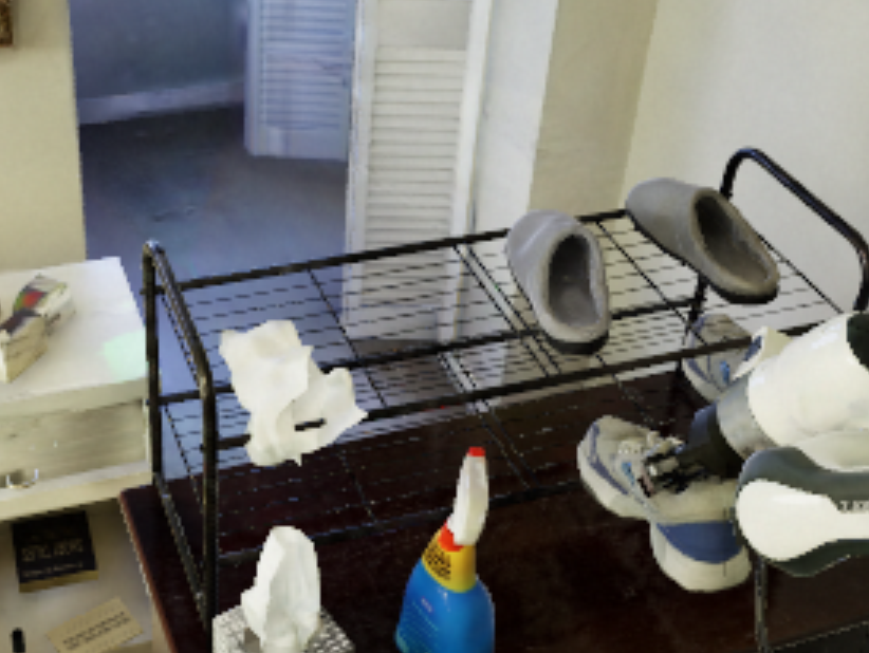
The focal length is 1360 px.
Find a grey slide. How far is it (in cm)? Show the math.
Position in the image: (566, 299)
Edge pixels: (520, 292), (605, 271)
Apparent size = sqrt((605 - 520)^2 + (292 - 271)^2) = 88 px
True size ≈ 10.2 cm
Depth = focal length * true size / apparent size = 1360 * 10.2 / 88 = 157.6 cm
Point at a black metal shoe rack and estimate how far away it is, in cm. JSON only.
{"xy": [210, 613], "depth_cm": 154.7}
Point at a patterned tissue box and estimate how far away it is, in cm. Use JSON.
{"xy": [283, 616], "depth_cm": 144.8}
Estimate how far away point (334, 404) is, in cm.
144.7
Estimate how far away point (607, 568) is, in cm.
171.0
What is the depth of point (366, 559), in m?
1.713
